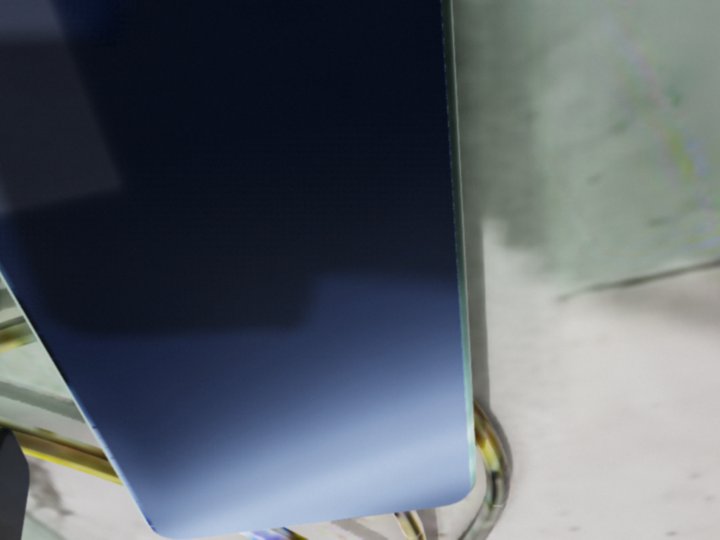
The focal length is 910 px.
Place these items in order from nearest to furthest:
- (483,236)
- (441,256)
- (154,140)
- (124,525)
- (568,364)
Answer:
(154,140)
(441,256)
(483,236)
(568,364)
(124,525)

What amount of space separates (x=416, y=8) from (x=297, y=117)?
2.5cm

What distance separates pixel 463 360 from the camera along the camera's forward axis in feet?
0.611

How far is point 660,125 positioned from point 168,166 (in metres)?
0.086

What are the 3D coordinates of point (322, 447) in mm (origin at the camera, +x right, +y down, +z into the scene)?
(-8, 40, 204)

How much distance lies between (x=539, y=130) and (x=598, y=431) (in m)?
0.105

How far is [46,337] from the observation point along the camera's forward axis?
170 mm

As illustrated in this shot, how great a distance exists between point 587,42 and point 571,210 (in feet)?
0.127

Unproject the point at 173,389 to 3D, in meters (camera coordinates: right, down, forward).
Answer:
(-0.038, 0.024, 0.184)

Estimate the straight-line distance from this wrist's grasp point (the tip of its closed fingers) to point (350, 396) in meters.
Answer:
0.080

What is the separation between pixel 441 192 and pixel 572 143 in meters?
0.030

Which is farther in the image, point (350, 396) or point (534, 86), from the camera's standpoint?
point (350, 396)

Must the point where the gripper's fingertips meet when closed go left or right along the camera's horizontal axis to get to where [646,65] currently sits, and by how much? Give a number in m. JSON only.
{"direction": "right", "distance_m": 0.045}

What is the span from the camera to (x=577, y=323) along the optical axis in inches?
8.05

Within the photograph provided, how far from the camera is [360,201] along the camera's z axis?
152mm

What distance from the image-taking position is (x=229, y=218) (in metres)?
0.153

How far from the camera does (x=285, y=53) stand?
13.1 cm

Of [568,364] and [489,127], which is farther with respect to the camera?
[568,364]

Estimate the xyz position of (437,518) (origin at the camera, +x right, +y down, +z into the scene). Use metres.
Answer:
(0.024, 0.076, 0.280)

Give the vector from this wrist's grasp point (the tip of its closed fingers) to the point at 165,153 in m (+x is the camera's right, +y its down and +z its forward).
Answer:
(-0.033, -0.040, 0.031)

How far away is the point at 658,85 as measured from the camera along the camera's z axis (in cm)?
15.5

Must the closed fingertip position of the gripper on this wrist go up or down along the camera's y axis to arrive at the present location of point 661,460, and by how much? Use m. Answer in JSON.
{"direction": "down", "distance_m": 0.030}

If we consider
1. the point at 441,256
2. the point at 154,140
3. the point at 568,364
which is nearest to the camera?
the point at 154,140

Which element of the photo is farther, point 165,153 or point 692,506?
point 692,506

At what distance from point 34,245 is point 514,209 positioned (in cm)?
8.9

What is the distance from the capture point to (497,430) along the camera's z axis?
0.240 meters

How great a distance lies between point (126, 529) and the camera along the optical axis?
0.974 feet
